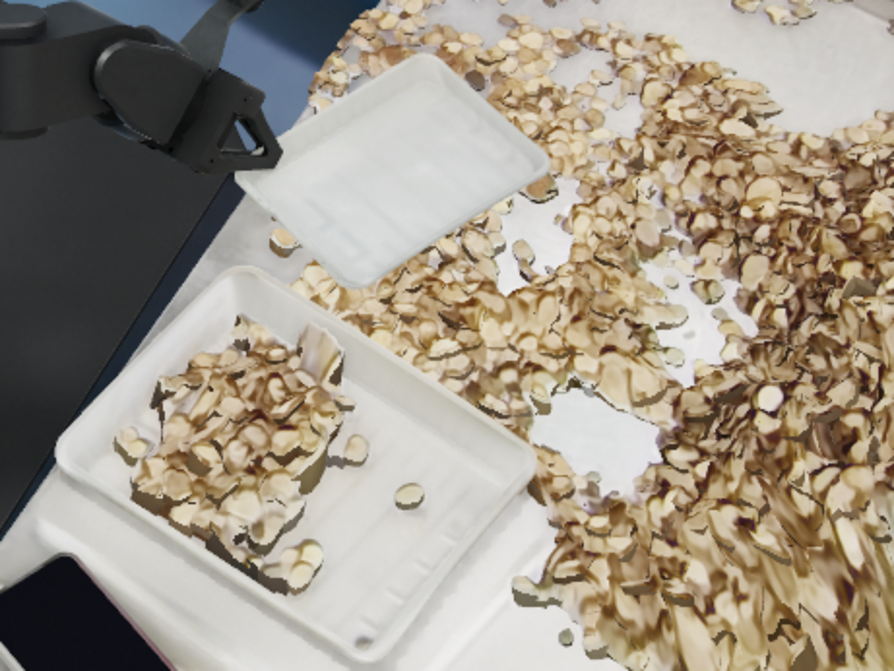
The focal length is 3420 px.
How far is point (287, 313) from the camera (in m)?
2.32
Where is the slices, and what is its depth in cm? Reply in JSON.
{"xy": [235, 458], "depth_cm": 223.4}
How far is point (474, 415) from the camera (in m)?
2.25
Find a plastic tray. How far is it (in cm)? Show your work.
Position in the image: (346, 511)
Endpoints: (139, 354), (459, 563)
Apparent span = √((459 - 139)² + (563 - 354)²) = 382 px
Real span ≈ 26.3 cm
Distance = focal length · real span / apparent span = 3420 · 26.3 / 382 = 235.5 cm
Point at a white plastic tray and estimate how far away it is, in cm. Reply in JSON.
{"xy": [384, 179], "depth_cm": 231.7}
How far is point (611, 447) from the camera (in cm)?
227.9
